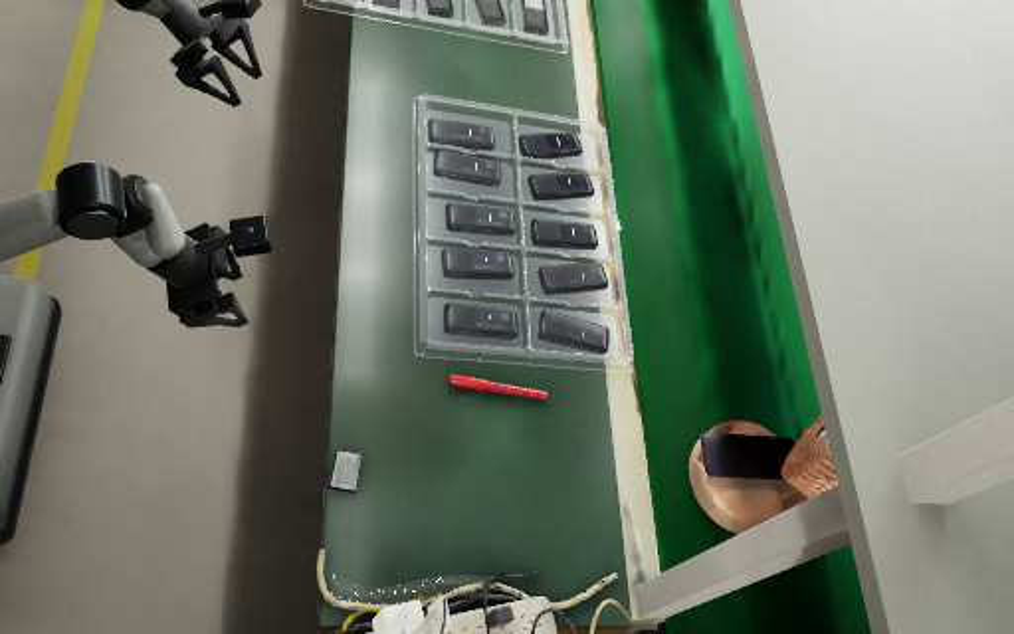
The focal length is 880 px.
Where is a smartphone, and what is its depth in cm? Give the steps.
Pixel: (747, 452)
Edge pixels: (744, 478), (747, 433)
Span in the image = √((747 − 744)² + (478 − 433)²) = 45 px
Physical span ≈ 6.6 cm
Depth = focal length × physical span / span in the image = 880 × 6.6 / 45 = 129.1 cm
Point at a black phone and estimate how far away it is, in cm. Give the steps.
Pixel: (492, 175)
Edge pixels: (434, 163), (501, 174)
Span in the image = √((501 − 434)² + (174 − 163)²) = 68 px
Physical span ≈ 10.7 cm
Depth = focal length × physical span / span in the image = 880 × 10.7 / 68 = 138.5 cm
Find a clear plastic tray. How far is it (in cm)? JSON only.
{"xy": [498, 294], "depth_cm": 128.0}
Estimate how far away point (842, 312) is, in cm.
76.9
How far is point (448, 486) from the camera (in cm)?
113.9
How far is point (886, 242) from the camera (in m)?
0.826
